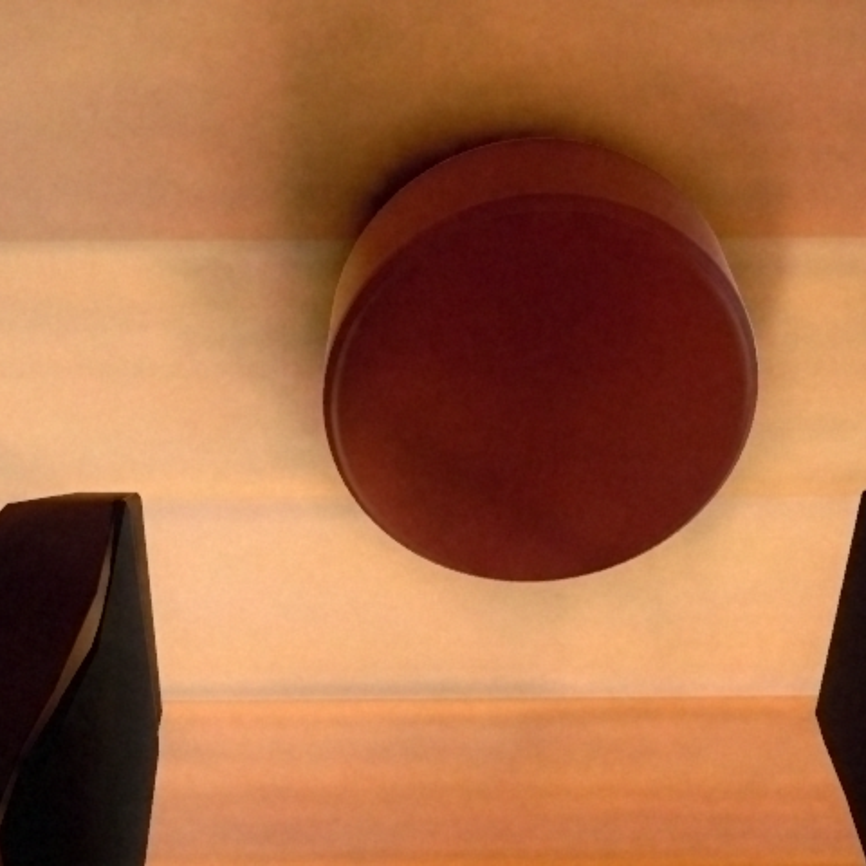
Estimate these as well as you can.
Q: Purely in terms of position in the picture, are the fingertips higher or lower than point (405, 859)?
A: Higher.
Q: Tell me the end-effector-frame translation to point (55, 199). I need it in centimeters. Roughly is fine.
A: Left 4 centimeters, then up 2 centimeters, then forward 4 centimeters.
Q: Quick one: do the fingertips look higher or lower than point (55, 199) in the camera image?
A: Lower.
